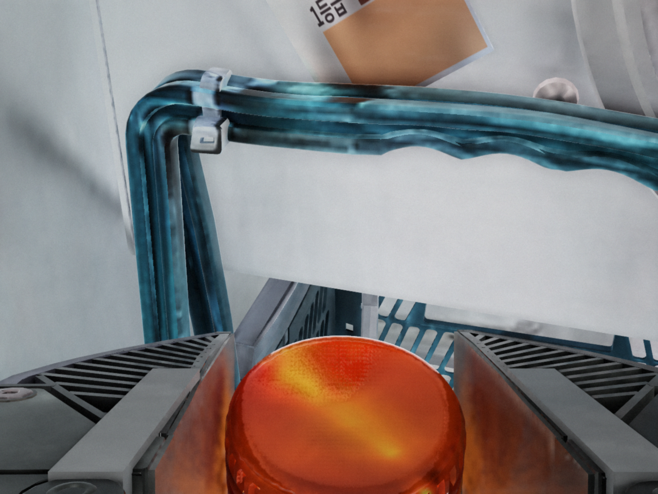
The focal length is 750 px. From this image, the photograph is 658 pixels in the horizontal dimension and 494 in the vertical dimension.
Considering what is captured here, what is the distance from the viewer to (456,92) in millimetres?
166

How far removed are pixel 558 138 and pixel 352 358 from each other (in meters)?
0.066

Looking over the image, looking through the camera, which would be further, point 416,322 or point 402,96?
point 416,322

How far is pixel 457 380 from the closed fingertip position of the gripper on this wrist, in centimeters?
2.1

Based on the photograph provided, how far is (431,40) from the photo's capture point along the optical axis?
0.576 feet

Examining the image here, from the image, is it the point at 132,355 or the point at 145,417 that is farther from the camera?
the point at 132,355

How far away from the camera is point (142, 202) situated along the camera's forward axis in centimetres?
18.6

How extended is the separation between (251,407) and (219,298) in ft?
0.356

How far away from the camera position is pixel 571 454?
0.067m

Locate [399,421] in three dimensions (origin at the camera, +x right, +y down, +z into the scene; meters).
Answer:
(0.011, 0.026, 0.114)

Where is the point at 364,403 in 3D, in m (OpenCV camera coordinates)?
(0.006, 0.024, 0.116)

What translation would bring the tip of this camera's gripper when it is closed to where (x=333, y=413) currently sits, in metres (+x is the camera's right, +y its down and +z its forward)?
(-0.002, -0.002, -0.019)

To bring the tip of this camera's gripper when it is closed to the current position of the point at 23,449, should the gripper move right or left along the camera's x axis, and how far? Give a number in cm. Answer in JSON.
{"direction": "left", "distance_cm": 3.0}

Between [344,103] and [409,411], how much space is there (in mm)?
74

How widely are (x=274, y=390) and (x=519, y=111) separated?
81 mm

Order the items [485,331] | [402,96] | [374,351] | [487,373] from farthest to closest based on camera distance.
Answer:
[485,331], [402,96], [374,351], [487,373]

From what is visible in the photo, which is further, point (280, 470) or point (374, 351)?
point (374, 351)

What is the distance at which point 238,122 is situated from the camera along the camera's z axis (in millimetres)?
171

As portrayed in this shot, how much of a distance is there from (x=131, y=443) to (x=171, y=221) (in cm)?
12.3

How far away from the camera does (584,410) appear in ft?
0.254

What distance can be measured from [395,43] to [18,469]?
140 mm

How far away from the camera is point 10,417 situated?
3.08 inches

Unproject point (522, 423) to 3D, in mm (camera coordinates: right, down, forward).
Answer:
(22, 20, 85)

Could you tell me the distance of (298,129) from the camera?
16.9 cm

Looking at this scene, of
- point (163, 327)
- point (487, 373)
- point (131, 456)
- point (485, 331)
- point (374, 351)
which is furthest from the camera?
point (485, 331)

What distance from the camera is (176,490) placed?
0.075 metres

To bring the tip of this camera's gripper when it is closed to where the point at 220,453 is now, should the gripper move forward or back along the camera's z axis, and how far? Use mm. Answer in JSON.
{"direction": "back", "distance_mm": 19}
